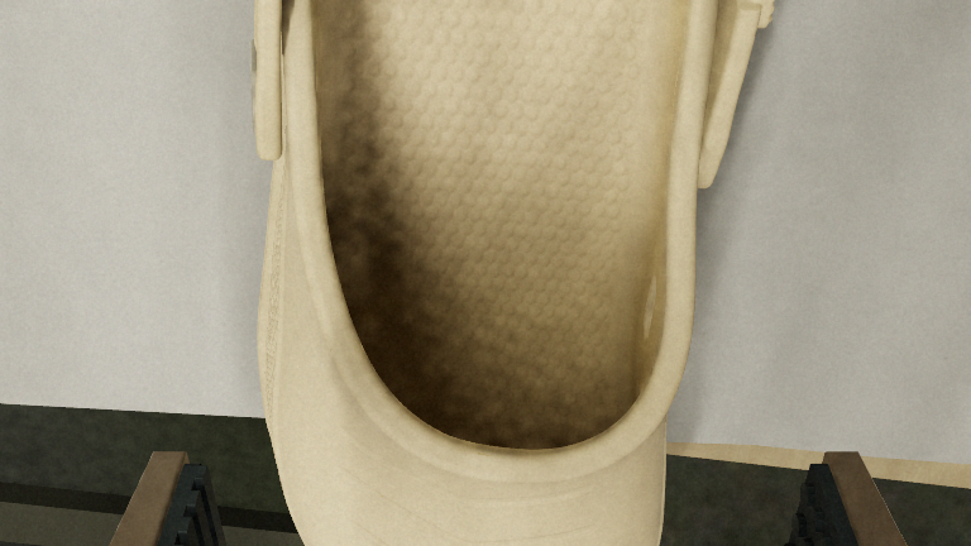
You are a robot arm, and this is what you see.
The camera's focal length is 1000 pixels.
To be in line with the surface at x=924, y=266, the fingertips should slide 12 centimeters to the right.
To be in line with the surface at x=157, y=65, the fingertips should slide 8 centimeters to the left.
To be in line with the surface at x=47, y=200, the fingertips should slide 12 centimeters to the left.
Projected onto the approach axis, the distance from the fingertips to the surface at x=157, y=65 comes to 12 centimeters.
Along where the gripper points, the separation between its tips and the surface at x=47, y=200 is 12 centimeters.
